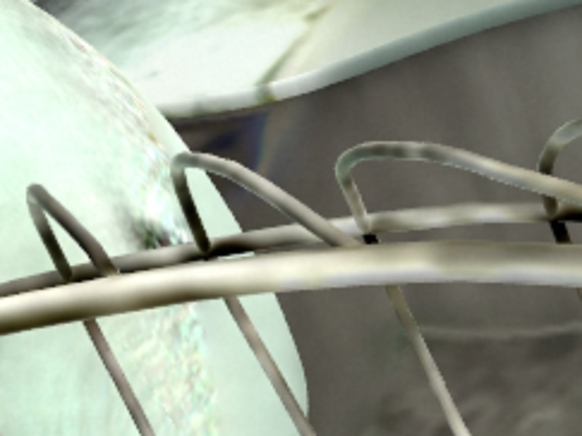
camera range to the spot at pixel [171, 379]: 13 in
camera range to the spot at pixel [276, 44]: 18 in
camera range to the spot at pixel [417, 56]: 17 in
